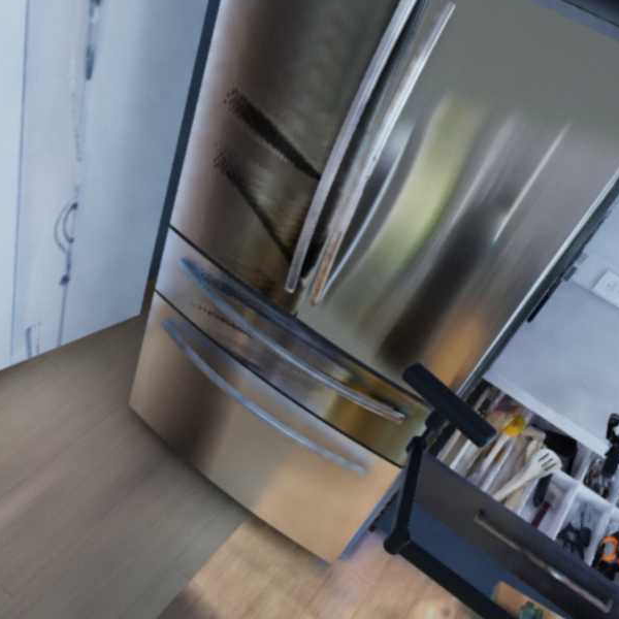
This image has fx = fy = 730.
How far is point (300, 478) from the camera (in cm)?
223.2
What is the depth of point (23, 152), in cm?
204.5
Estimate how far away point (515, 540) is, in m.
1.684
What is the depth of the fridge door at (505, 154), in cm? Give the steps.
True size: about 88.7 cm
Endpoints: (395, 383), (577, 6)
Size in pixels = sqrt((577 - 395)^2 + (383 - 6)^2) = 419 px
Distance = focal length * true size / size in pixels = 730 * 88.7 / 419 = 154.5 cm
